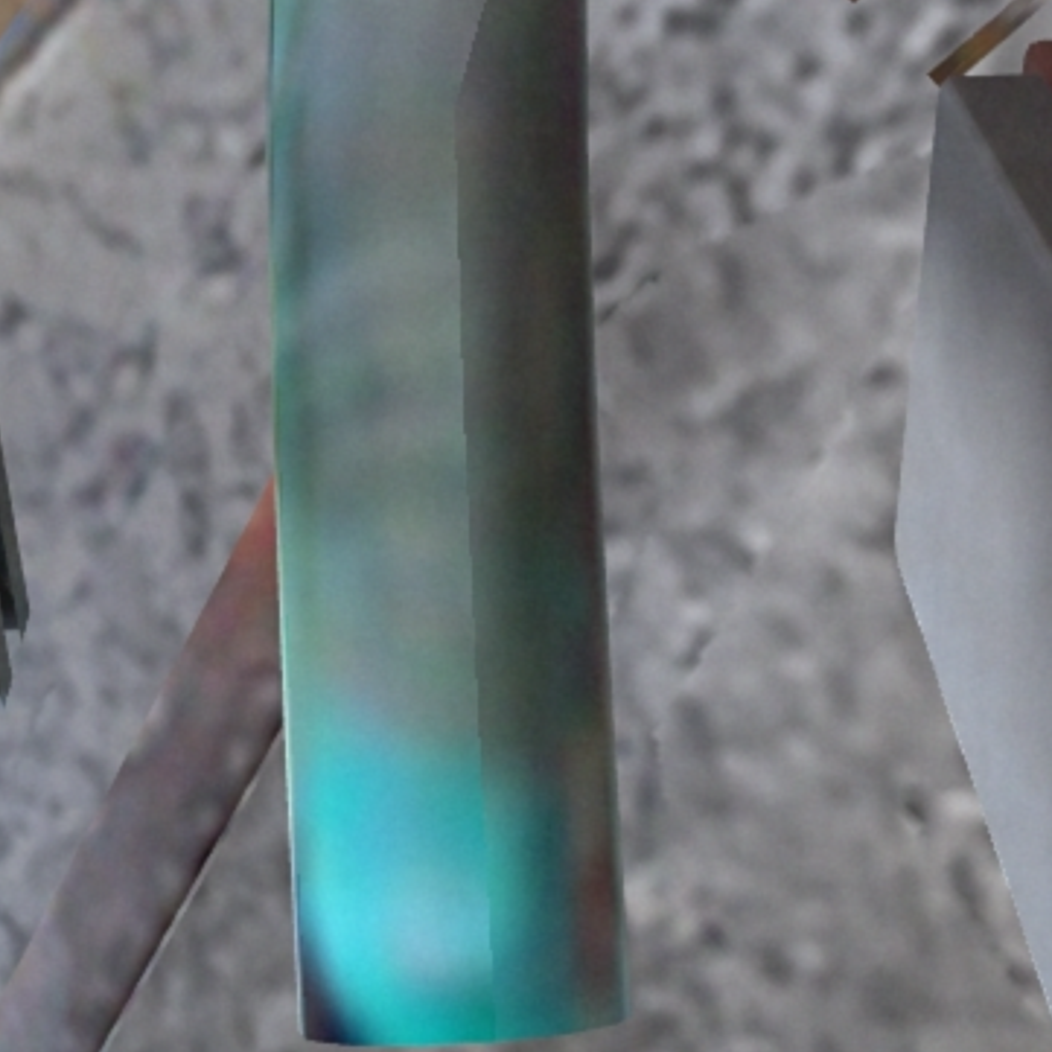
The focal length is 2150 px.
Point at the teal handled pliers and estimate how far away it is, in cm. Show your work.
Position in the image: (421, 42)
Endpoints: (271, 362), (594, 353)
Apparent span = √((594 − 271)² + (362 − 353)²) = 323 px
Physical span ≈ 1.2 cm
Depth = focal length × physical span ÷ apparent span = 2150 × 1.2 ÷ 323 = 8.0 cm
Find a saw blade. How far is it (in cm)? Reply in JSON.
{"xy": [94, 919], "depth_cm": 19.1}
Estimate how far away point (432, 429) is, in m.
0.07
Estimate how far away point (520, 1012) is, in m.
0.07
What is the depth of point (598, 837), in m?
0.07
